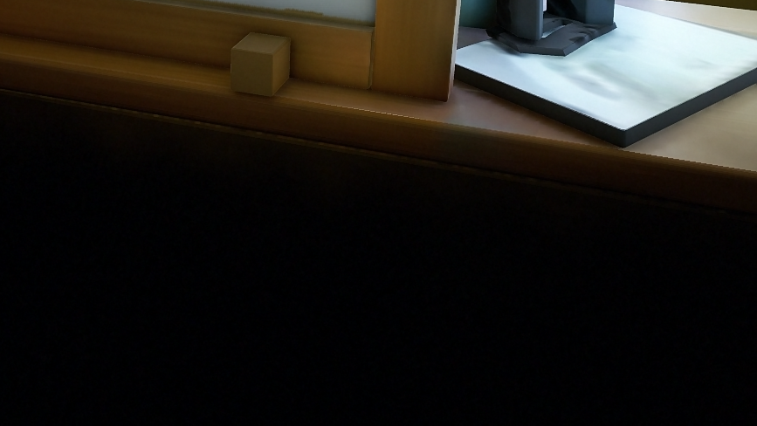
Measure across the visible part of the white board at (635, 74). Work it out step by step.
Physical span ~ 22.7 cm
Endpoints: (491, 27), (718, 101)
Apparent span = sqrt((718 - 491)**2 + (101 - 27)**2) = 239 px
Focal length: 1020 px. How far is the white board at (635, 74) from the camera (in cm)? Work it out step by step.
Distance = focal length * physical span / apparent span = 1020 * 22.7 / 239 = 96.9 cm
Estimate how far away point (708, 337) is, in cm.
84.9
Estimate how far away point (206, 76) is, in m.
0.946
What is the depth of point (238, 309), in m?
1.002
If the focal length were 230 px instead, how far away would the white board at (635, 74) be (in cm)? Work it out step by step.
Distance = focal length * physical span / apparent span = 230 * 22.7 / 239 = 21.8 cm
